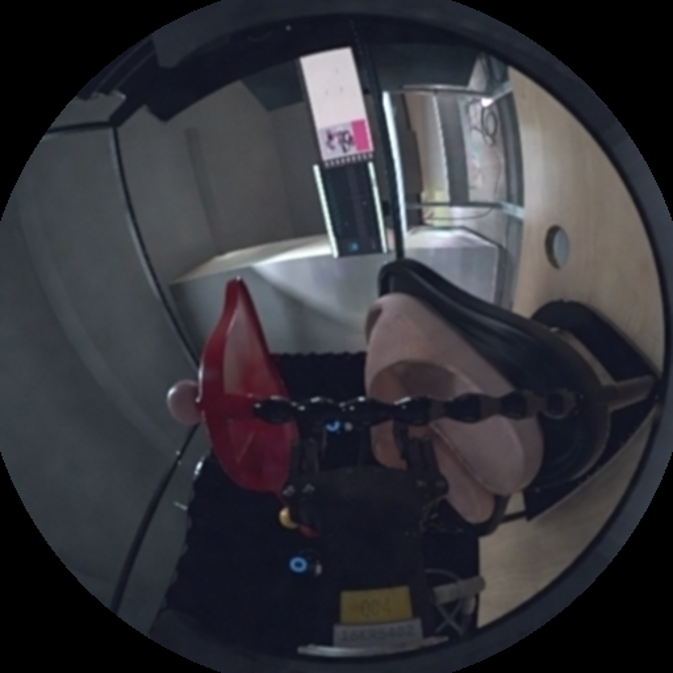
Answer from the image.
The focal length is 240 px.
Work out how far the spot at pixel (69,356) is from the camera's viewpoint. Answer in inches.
36.3 inches
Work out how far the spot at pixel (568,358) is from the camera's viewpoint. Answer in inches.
3.6 inches
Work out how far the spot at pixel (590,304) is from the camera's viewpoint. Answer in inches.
5.6 inches
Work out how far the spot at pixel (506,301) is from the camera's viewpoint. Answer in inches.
53.8 inches
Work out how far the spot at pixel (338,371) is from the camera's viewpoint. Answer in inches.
65.3 inches
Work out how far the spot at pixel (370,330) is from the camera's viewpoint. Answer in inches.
12.6 inches
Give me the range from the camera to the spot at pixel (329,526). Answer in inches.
3.5 inches
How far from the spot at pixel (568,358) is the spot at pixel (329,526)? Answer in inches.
5.9 inches
